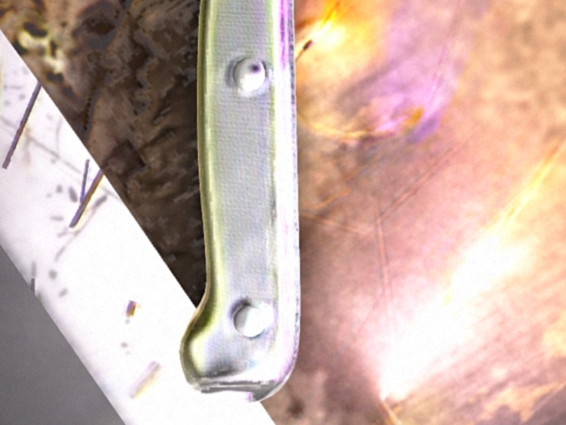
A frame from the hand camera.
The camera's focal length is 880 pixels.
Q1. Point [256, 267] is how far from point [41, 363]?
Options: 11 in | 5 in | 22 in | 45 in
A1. 22 in

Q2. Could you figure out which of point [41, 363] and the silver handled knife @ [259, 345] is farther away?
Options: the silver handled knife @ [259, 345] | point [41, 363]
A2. point [41, 363]

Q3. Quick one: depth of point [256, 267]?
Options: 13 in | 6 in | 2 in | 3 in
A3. 6 in

